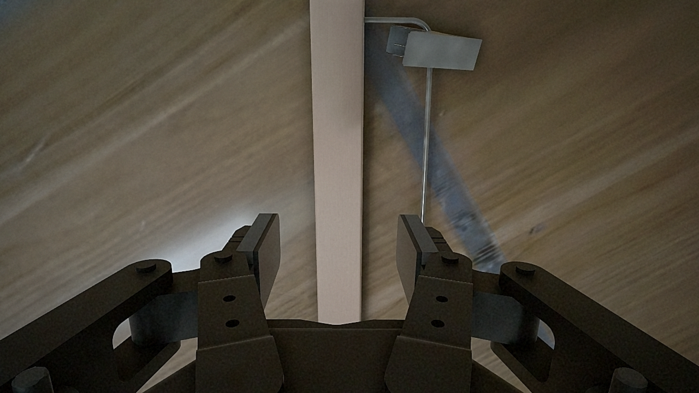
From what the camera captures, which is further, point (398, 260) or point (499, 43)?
point (499, 43)

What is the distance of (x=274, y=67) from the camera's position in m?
0.229

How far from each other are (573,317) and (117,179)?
246 mm

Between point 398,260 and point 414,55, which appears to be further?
point 414,55

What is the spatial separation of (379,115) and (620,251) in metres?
0.184

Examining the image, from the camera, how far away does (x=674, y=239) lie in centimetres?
26.8

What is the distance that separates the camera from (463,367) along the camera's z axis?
0.061 metres

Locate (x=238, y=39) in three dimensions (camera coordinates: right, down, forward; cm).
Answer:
(-6.1, -8.6, 22.4)

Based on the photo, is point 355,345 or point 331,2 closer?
point 355,345

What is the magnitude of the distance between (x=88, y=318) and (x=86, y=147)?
0.191 meters

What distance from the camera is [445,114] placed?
240 mm

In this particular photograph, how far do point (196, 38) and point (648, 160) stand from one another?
0.277 metres

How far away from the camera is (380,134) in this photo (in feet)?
0.793

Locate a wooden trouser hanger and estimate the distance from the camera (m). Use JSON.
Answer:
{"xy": [344, 53], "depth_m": 0.211}

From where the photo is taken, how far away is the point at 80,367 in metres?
0.080

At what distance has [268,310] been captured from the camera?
0.895ft

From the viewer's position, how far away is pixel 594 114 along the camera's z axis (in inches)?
9.56

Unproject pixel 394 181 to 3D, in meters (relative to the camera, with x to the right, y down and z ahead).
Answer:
(0.028, -0.009, 0.250)
